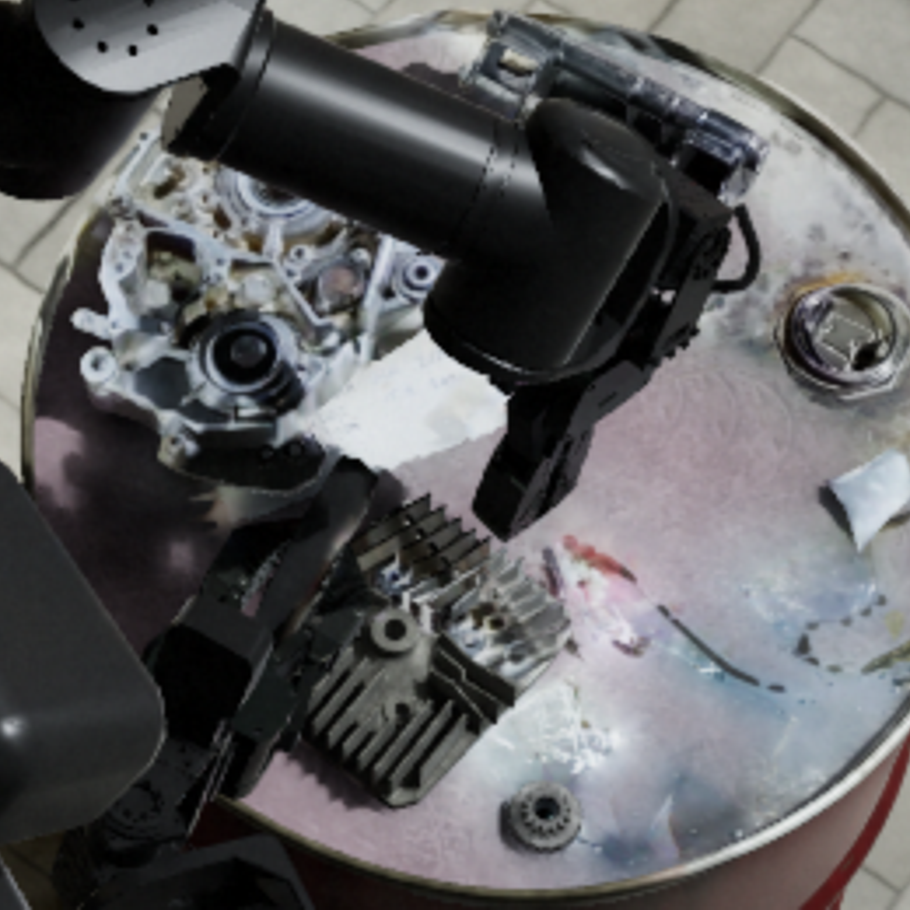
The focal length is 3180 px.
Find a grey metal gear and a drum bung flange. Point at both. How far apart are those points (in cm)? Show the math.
Grey metal gear: at (537, 831), depth ≈ 176.2 cm
Drum bung flange: at (855, 390), depth ≈ 187.8 cm
Offset in the image plane ≈ 32.0 cm
Depth offset = 187.8 − 176.2 = 11.6 cm
Distance = √(offset in the image plane² + depth offset²) = √(32.0² + 11.6²) = 34.0 cm
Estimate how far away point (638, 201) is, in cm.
150.9
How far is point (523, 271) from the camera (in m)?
1.527
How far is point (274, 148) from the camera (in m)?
1.501
